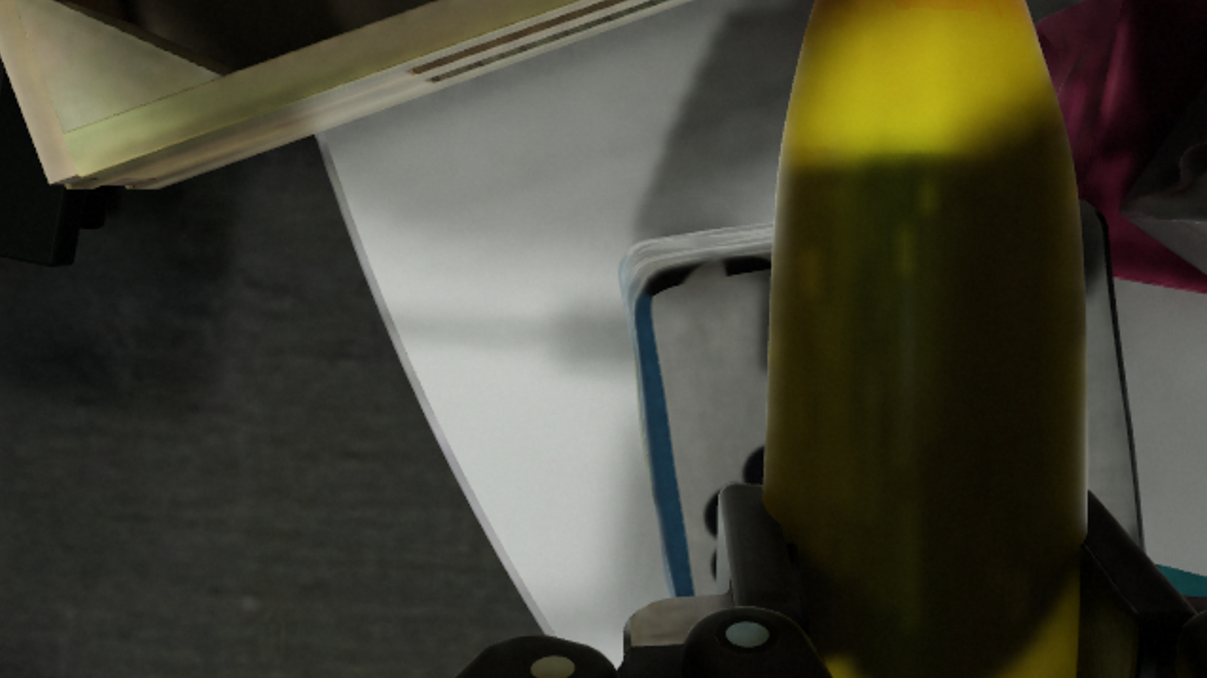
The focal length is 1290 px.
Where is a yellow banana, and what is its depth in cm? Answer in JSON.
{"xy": [936, 349], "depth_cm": 14.1}
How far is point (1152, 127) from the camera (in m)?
0.24
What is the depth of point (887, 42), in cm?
14.8
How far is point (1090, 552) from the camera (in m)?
0.14
